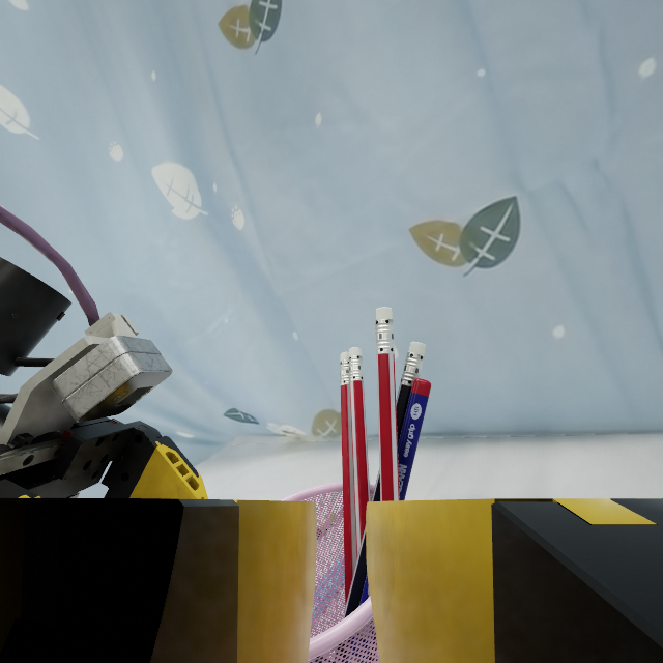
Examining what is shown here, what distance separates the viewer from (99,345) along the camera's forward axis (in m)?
0.182

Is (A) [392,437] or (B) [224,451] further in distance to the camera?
(B) [224,451]

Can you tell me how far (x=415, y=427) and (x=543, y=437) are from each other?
0.836ft

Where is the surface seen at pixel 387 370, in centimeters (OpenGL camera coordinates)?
(2.2, -1.5, -14.5)

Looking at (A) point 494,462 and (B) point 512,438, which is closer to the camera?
(A) point 494,462

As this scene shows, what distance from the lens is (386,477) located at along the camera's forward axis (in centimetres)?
13.8

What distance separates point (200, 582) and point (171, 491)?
27.2cm

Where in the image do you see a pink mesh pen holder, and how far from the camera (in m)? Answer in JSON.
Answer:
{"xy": [324, 643], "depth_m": 0.103}

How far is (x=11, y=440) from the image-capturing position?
7.26 inches

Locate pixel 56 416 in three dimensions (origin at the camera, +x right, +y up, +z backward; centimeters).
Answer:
(-15.2, -4.7, -20.8)

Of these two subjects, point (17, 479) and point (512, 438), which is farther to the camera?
point (512, 438)

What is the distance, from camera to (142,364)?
188 mm

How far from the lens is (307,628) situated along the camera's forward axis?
0.201 feet

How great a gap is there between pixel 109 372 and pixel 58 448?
66 millimetres

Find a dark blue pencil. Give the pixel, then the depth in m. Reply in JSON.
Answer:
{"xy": [419, 412], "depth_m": 0.148}

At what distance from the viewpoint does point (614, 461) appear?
27.8 centimetres

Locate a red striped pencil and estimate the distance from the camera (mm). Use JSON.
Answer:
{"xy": [357, 478], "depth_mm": 169}

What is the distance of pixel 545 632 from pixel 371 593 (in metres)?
0.064

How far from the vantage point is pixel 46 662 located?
1.2 centimetres

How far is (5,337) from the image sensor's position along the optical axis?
0.220 m
